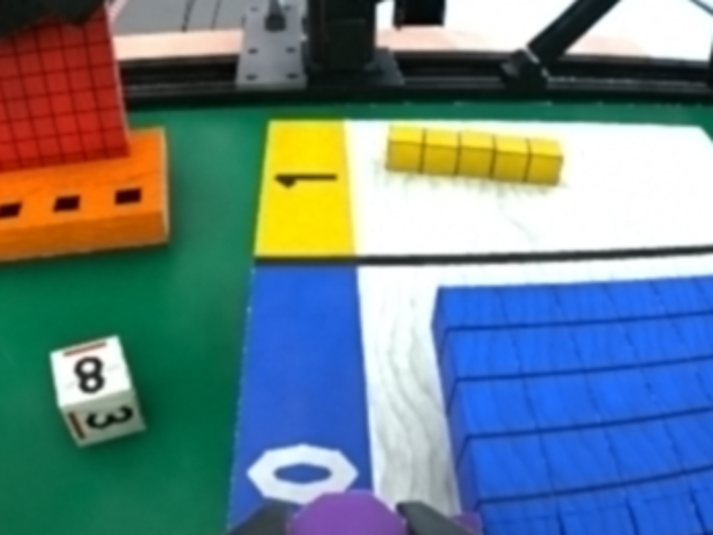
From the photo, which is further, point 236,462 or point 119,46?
point 119,46

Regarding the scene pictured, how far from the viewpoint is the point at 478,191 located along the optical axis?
0.785 ft

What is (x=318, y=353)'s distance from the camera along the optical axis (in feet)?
0.58

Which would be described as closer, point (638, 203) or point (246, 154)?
point (638, 203)

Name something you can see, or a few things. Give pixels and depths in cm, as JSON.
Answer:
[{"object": "red square plate", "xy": [25, 83], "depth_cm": 31.2}, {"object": "stand", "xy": [85, 224], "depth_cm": 31.7}]

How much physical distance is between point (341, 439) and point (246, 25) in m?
0.49

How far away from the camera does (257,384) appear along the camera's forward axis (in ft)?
0.55

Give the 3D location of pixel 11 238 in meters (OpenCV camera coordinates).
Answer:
(-0.190, -0.012, 0.310)

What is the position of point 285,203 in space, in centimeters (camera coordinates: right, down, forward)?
(-2.6, -2.3, 22.9)

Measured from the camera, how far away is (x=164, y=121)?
0.45m

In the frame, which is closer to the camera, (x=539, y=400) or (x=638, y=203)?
(x=539, y=400)

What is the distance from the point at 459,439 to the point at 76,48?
0.978ft

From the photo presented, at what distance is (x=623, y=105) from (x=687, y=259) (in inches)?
13.31

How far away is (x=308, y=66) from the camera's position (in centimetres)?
46.9

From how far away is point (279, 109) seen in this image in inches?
18.47

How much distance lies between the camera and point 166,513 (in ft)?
0.75

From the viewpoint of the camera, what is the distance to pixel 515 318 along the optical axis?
139 mm

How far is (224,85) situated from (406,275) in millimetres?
326
